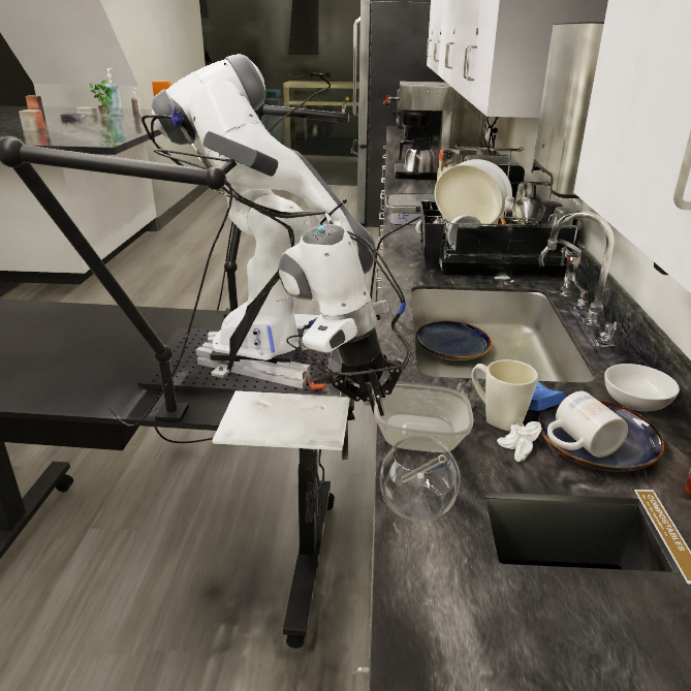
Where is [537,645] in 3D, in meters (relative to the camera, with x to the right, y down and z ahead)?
(0.236, 0.368, 0.730)

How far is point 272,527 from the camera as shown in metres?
2.074

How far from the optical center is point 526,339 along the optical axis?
1.766m

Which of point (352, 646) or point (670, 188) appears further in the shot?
point (352, 646)

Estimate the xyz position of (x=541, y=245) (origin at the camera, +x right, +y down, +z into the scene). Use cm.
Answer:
(59.5, -30.4, 178.1)

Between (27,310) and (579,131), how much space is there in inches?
65.05

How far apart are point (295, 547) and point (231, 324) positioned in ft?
2.919

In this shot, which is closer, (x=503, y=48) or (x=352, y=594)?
(x=503, y=48)

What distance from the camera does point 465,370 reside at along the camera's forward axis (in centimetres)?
161.7

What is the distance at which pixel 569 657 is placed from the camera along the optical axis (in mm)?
715

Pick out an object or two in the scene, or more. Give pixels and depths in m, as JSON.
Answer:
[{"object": "white mug", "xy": [609, 430], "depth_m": 1.017}, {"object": "dark blue plate", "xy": [433, 334], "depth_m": 1.754}, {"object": "white bowl", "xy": [642, 386], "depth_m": 1.233}]

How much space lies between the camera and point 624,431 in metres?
1.029

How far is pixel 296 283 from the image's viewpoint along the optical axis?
3.245 feet

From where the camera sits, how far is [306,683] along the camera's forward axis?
1583 millimetres

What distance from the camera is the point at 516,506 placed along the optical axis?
3.218ft

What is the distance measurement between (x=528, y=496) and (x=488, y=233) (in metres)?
1.000

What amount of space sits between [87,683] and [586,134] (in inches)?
68.29

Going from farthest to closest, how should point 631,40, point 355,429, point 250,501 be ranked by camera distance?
point 355,429 → point 250,501 → point 631,40
